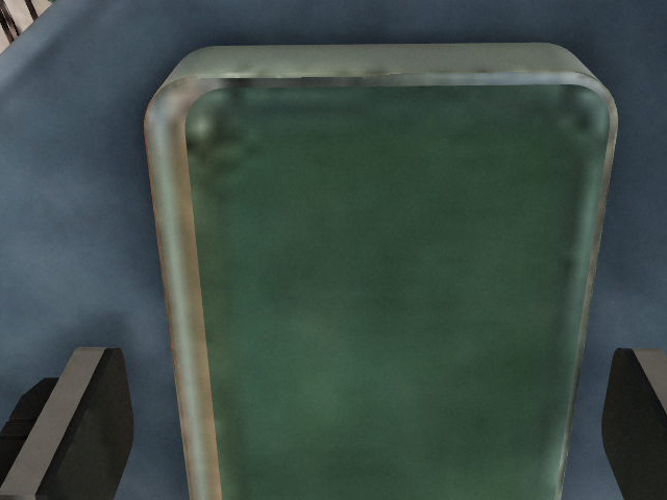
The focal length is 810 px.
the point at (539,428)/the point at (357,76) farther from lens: point at (539,428)
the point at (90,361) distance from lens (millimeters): 134
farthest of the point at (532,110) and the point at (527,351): point at (527,351)
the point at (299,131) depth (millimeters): 125
